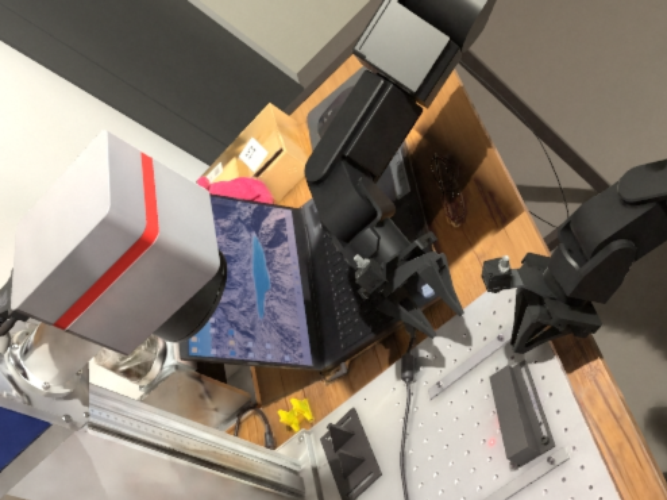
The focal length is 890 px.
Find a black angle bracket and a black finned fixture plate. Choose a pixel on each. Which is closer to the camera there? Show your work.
Black angle bracket: at (513, 393), depth ~ 102.2 cm
Black finned fixture plate: at (355, 450), depth ~ 117.8 cm
Depths: 102.2 < 117.8
Closer to the camera: black angle bracket
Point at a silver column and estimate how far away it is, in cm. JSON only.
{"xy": [154, 491], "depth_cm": 107.7}
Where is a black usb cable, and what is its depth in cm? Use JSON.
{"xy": [407, 360], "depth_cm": 116.2}
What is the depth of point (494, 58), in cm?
252.7
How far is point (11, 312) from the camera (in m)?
0.668
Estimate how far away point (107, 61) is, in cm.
212.9
